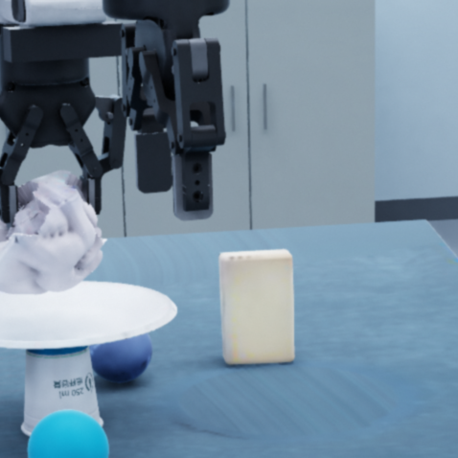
which is deeper the bright blue ball @ (82, 453) or the sponge @ (259, 274) sponge
teleop here, will the sponge @ (259, 274) fit between the pads at 20 cm open? yes
Tell me how long the sponge @ (259, 274) is, end to end. Answer in cm. Just the number. 11
